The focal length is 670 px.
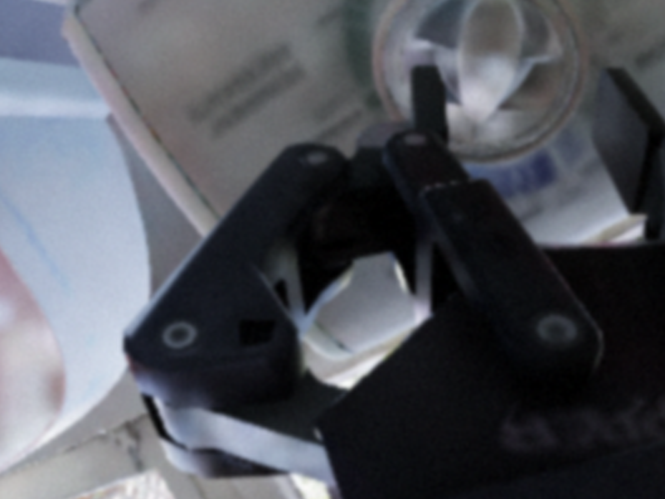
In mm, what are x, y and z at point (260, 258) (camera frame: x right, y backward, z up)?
(-11, -99, -1)

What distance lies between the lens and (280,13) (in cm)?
20.9

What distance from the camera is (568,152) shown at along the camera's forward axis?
21.6cm

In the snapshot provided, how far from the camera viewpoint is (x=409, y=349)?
8.8 centimetres

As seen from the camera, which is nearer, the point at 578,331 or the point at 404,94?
the point at 578,331

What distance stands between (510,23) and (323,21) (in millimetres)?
63

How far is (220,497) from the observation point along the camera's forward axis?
25.99 inches

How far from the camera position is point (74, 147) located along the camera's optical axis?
35.0 cm

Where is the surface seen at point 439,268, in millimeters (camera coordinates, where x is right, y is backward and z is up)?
(17, -107, -3)

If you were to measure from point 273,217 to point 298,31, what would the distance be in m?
0.12

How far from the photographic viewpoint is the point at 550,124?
209 mm

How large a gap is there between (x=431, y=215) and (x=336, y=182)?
22 millimetres

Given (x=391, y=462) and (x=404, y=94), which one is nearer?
(x=391, y=462)

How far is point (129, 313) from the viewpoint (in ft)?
1.22

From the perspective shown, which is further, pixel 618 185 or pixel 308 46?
pixel 308 46

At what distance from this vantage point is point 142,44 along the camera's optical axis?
224 mm

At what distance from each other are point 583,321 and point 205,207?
186 mm
